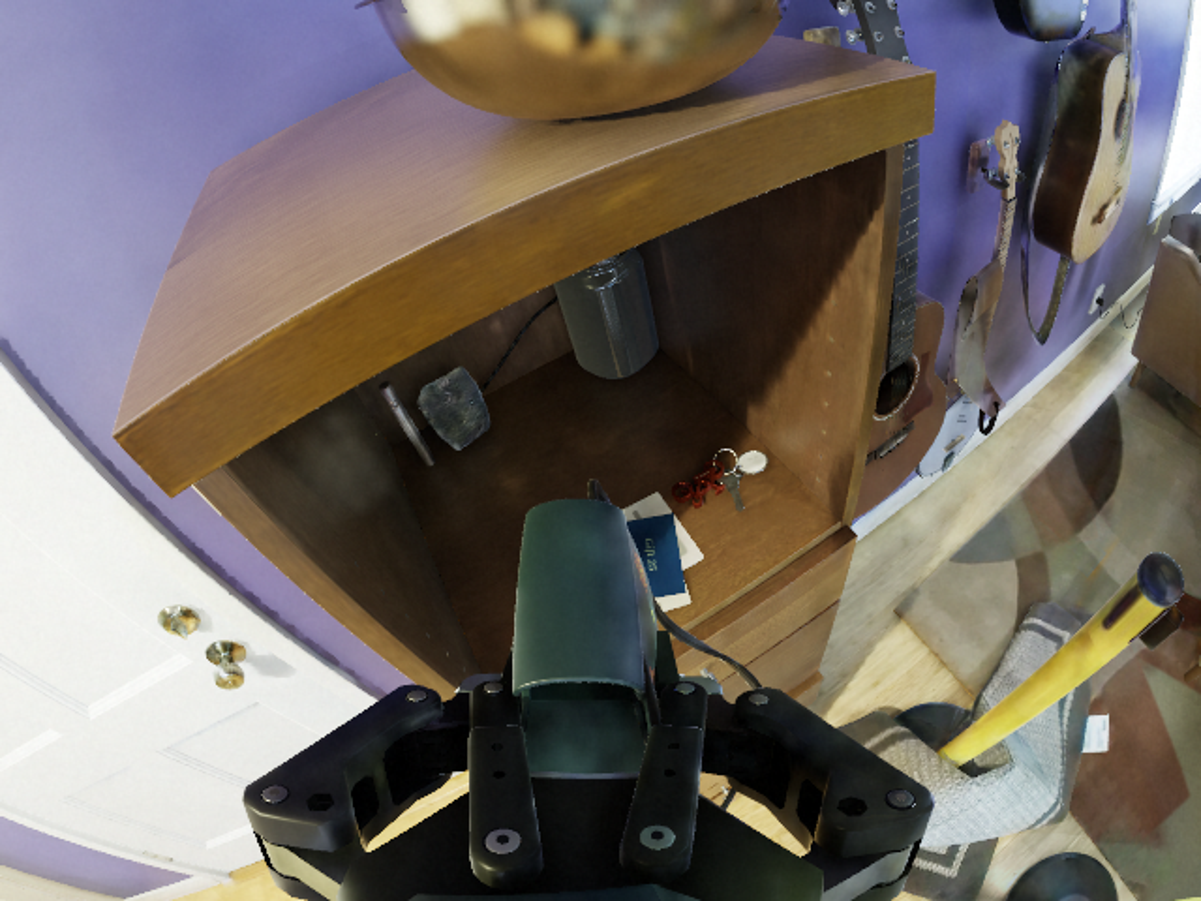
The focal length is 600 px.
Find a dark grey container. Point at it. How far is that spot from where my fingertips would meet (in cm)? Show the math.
Where the fingertips would meet: pixel (592, 654), depth ≈ 18.7 cm
Dark grey container: pixel (618, 295), depth ≈ 59.8 cm
Ahead = object depth - fingertip depth = 59.8 - 18.7 = 41.1 cm
Right of the fingertips ≈ 2.1 cm
Down from the fingertips ≈ -22.3 cm
Distance = sqrt(ahead^2 + right^2 + down^2) = sqrt(41.1^2 + 2.1^2 + (-22.3)^2) = 46.8 cm
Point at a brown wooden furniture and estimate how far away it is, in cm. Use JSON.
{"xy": [732, 637], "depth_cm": 49.7}
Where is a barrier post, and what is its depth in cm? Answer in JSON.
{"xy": [1124, 624], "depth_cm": 47.9}
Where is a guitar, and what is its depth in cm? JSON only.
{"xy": [1079, 211], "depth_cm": 84.2}
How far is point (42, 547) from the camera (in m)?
0.522
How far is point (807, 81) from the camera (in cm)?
21.5
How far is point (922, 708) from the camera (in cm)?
127.2
